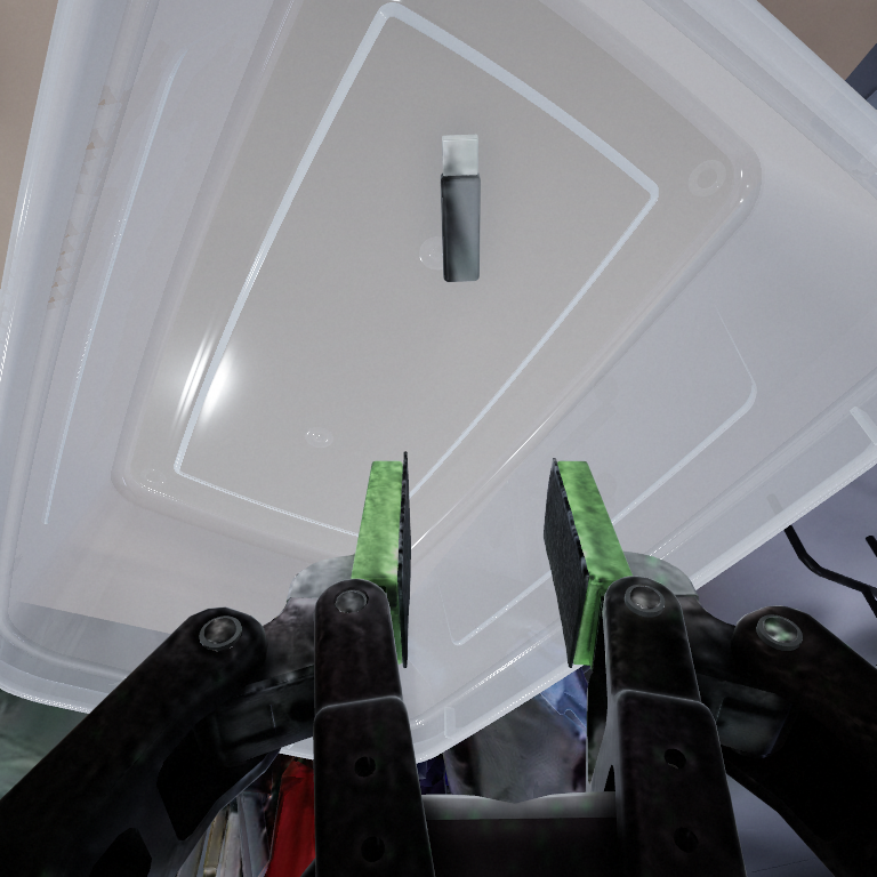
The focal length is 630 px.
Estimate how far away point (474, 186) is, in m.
0.217
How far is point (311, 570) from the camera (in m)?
0.113
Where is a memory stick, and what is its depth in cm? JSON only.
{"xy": [465, 233], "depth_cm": 22.8}
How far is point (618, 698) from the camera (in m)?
0.082
